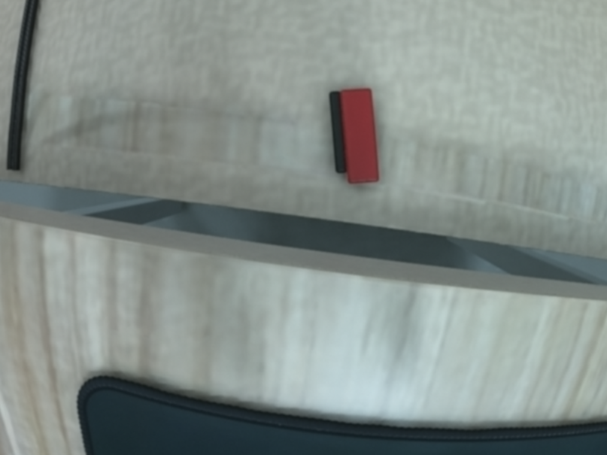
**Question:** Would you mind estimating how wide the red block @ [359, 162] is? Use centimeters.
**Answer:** 1.5 cm

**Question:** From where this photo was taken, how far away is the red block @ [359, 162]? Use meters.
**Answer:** 0.134 m

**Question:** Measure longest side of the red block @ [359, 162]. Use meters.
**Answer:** 0.034 m

